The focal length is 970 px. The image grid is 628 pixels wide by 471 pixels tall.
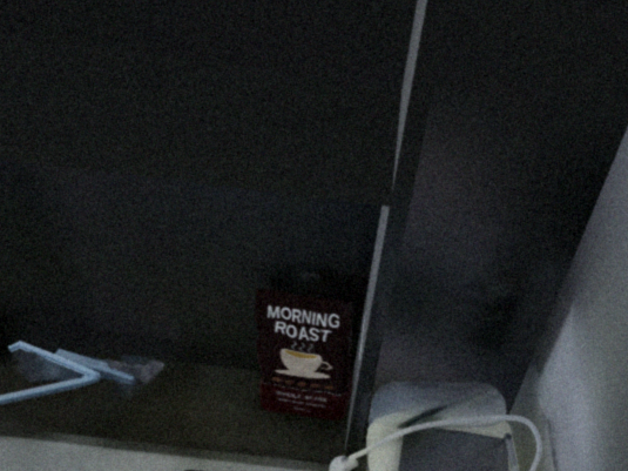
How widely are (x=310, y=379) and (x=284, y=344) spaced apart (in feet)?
0.22

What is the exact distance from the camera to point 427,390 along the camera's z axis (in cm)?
123.7

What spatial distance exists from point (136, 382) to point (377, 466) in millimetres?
418

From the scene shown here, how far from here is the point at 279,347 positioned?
132.5 centimetres

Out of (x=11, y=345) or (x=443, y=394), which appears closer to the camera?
(x=443, y=394)

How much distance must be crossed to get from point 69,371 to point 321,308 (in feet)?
1.31

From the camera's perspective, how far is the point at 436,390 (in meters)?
1.24

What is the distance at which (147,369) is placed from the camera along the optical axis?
1403 millimetres

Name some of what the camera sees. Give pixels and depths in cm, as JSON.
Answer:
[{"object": "open blue bag clip", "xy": [26, 395], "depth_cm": 138.1}, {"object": "water tank", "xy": [398, 392], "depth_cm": 123.2}, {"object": "dark red coffee bag", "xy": [299, 367], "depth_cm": 133.6}]

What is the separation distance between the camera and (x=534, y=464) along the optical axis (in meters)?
1.21

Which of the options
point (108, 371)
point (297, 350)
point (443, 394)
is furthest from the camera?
point (108, 371)

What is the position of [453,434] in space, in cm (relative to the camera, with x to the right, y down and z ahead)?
(17.3, 24.6, 119.1)

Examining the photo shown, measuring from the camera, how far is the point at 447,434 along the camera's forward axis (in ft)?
3.91

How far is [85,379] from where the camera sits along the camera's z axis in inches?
55.15

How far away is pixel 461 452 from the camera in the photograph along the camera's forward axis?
117.4cm

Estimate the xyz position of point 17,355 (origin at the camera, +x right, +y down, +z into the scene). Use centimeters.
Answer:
(-42.9, 17.4, 142.6)

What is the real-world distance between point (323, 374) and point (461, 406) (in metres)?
0.21

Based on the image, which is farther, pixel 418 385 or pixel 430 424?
pixel 418 385
